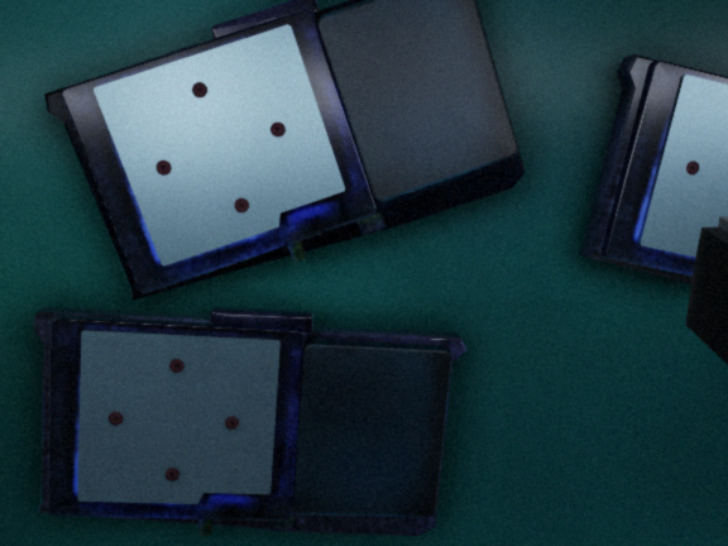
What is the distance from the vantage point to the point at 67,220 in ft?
0.678

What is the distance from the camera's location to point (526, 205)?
0.221 metres

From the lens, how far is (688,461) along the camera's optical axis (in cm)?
24.1

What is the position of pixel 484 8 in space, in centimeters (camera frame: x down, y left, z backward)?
(-7.8, -3.5, -21.0)

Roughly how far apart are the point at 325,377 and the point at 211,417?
0.035 meters

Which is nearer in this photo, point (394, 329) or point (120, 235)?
point (120, 235)

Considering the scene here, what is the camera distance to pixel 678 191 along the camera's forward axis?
0.694 ft

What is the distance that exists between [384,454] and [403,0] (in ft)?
0.426

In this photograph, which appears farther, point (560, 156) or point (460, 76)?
point (560, 156)

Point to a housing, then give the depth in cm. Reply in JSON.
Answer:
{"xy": [295, 111], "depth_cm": 19.6}

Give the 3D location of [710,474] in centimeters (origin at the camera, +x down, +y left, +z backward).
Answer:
(6.8, -11.8, -24.3)

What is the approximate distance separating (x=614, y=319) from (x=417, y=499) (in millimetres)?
85

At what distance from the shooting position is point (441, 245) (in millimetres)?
220

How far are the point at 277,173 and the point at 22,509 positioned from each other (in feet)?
0.426

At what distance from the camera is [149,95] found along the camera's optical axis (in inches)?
7.52

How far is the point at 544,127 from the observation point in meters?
0.218

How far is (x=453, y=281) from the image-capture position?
8.75 inches
